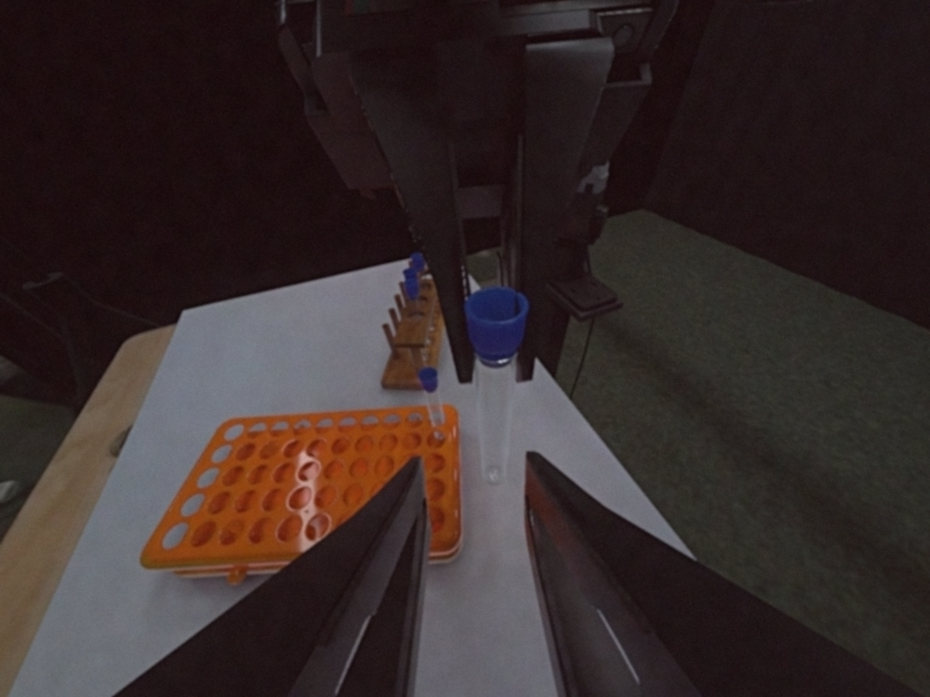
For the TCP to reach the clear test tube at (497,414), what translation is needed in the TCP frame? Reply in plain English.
Roughly 0.9 cm to the right, 1.3 cm up and 1.3 cm forward.
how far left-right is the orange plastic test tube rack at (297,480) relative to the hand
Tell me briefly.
Probably 14.3 cm to the left.
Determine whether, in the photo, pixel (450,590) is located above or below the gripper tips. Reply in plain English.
Pixel (450,590) appears below the gripper tips in the photo.
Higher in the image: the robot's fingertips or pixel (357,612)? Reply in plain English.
The robot's fingertips are higher in the image.
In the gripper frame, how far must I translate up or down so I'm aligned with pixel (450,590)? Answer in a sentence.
The up/down move of the end effector in its own frame that lines it up with pixel (450,590) is 18.8 cm down.
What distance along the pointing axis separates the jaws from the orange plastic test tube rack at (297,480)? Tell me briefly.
12.8 cm forward.
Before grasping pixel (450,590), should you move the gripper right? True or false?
false
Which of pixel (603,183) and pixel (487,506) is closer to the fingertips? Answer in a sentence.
Pixel (487,506) is nearer.
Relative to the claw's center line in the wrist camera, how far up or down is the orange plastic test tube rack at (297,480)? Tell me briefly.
Looks like 12.3 cm down.
